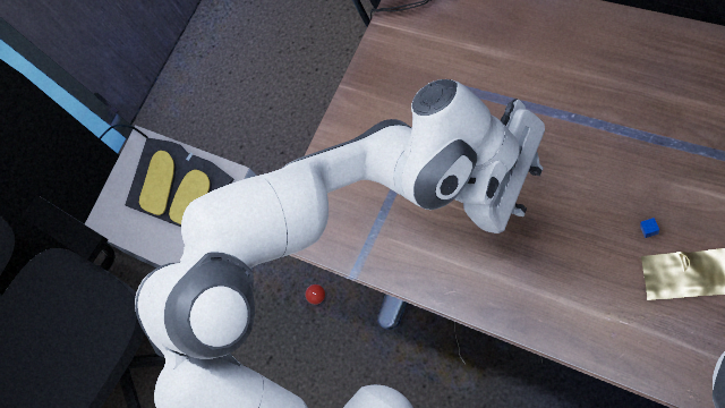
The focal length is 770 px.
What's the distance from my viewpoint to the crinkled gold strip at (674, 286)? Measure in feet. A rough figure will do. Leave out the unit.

4

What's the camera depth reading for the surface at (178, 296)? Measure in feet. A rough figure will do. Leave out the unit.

3

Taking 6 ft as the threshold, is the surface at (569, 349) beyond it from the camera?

no

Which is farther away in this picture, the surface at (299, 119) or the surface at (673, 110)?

surface at (299, 119)

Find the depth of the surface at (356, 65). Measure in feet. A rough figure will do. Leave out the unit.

6

